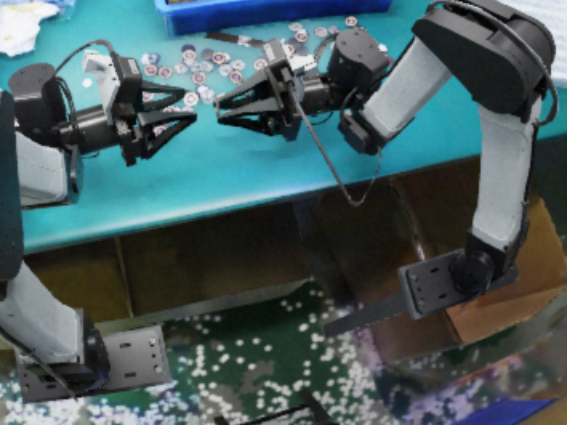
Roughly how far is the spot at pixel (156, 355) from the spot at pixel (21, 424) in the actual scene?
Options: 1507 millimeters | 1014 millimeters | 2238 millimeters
1014 millimeters
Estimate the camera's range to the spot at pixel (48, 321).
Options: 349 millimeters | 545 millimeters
349 millimeters
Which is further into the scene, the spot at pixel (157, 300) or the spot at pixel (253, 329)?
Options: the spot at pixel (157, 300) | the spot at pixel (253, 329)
the spot at pixel (253, 329)
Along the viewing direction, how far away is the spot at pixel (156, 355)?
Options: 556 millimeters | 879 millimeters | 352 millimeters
556 millimeters
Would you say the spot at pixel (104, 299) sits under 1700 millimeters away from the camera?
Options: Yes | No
Yes
